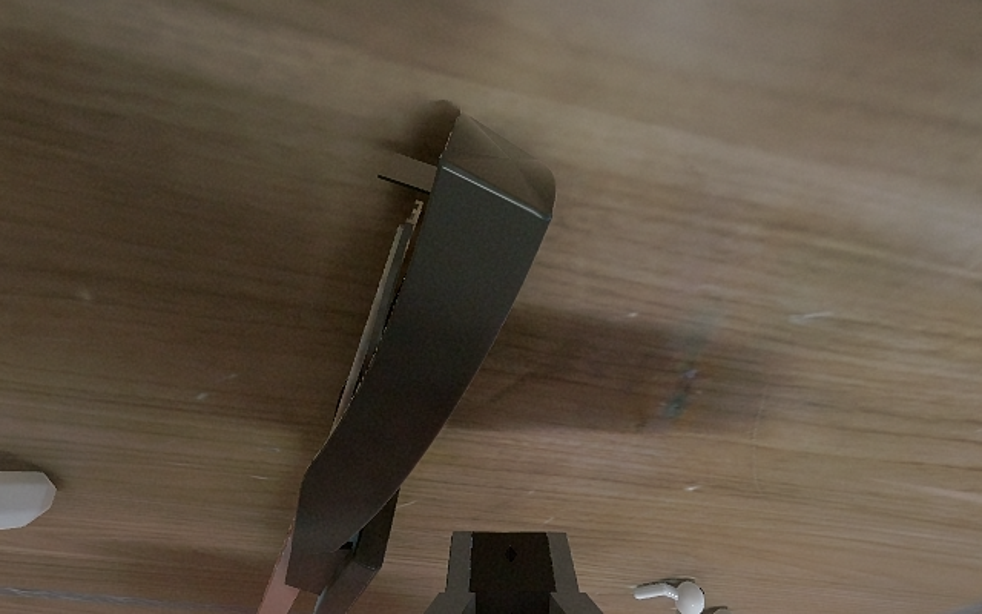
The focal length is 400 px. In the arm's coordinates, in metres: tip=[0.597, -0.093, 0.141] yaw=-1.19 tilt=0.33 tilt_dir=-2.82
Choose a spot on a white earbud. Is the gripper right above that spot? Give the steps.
White earbud: at (686, 604)
Going straight down, the gripper lands at: (506, 409)
Gap right in the picture ≈ 0.104 m
Gap up in the picture ≈ -0.150 m
Picture right, in the arm's axes = (cos(yaw), sin(yaw)) = (cos(-1.19), sin(-1.19)) = (0.372, -0.928)
Picture up, in the arm's axes = (-sin(yaw), cos(yaw)) = (0.928, 0.372)
Move = gap right × picture right + gap up × picture up = 0.104 × (0.372, -0.928) + (-0.150) × (0.928, 0.372) = (-0.101, -0.152) m
Target = tip + move = (0.597, -0.093) + (-0.101, -0.152) = (0.496, -0.245) m
Distance to move = √((-0.101)² + (-0.152)²) = 0.182 m
Lined up (within 0.02 m)? 0.182 ≥ 0.02, so no
